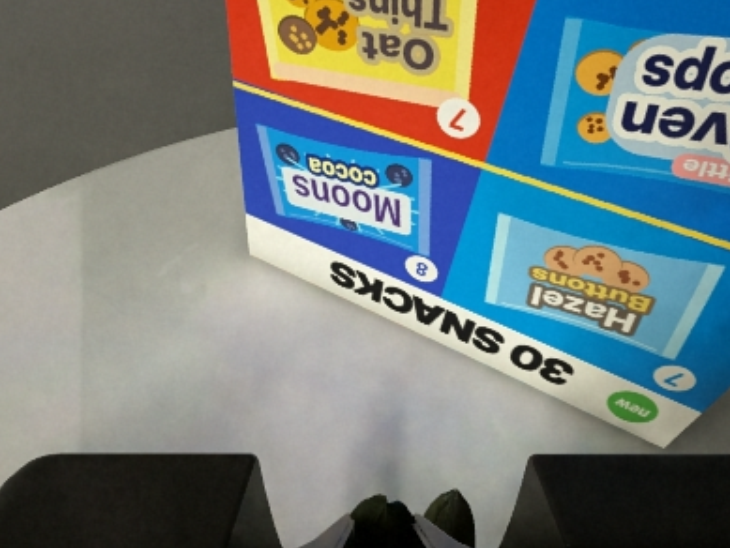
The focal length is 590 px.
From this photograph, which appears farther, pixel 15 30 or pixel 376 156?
pixel 15 30

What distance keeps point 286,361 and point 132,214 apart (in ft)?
0.443

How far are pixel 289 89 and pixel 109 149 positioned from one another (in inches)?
17.79

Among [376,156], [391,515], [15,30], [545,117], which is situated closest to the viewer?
[391,515]

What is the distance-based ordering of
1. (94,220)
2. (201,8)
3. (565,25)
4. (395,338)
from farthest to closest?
(201,8) → (94,220) → (395,338) → (565,25)

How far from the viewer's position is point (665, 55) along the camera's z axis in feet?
0.568

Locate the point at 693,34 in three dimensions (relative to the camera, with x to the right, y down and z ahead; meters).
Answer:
(0.093, -0.068, 0.167)

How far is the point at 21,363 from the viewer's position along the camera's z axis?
27.4 cm

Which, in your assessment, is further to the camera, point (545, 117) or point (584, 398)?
point (584, 398)

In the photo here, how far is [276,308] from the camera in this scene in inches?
12.31

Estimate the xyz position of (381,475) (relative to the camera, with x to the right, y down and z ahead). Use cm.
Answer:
(0.7, 8.8, 25.8)

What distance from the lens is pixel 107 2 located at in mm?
523

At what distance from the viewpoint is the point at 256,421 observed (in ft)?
0.881

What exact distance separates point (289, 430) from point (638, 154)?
18.2cm

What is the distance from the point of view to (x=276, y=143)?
264 mm

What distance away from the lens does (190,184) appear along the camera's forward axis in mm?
369

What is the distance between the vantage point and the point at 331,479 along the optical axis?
0.835 ft

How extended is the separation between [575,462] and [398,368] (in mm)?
252

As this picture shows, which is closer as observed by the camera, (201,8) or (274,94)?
(274,94)

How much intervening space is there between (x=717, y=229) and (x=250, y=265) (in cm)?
22.6

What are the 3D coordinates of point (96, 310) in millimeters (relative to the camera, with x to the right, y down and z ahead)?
(-135, 18, 298)

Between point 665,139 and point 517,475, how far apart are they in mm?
157

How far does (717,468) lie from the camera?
46 millimetres
